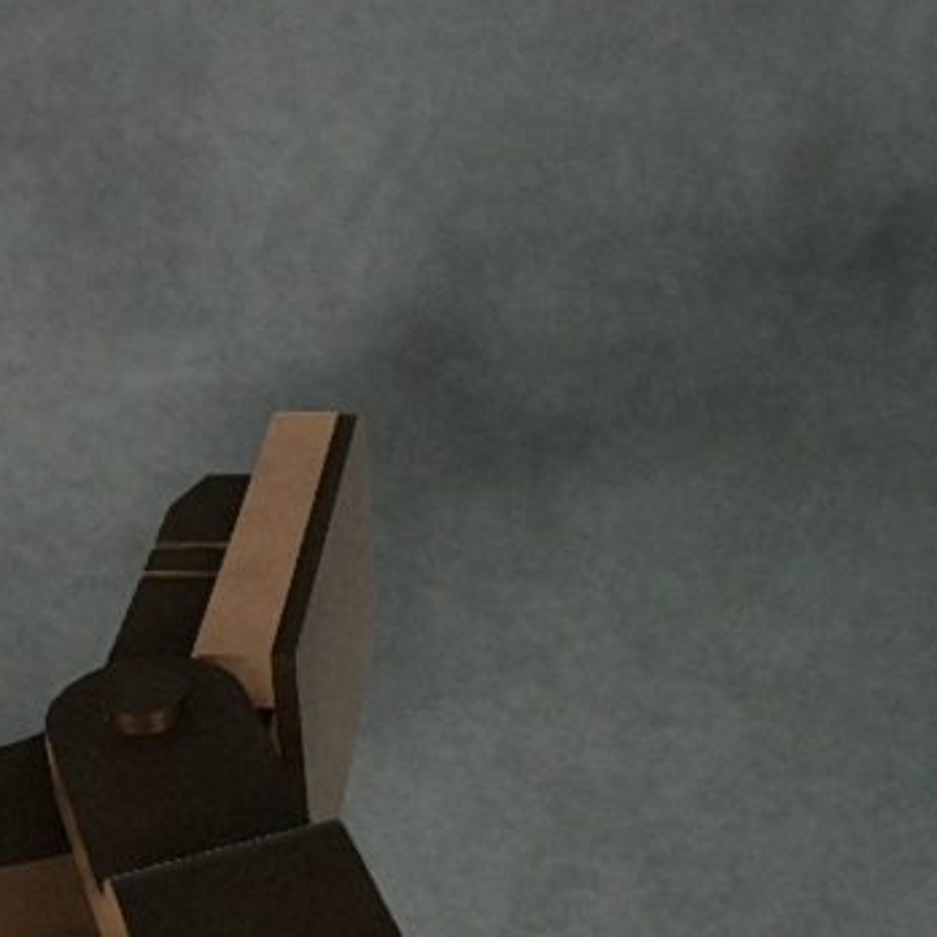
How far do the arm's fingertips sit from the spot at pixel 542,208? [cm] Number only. 3.3
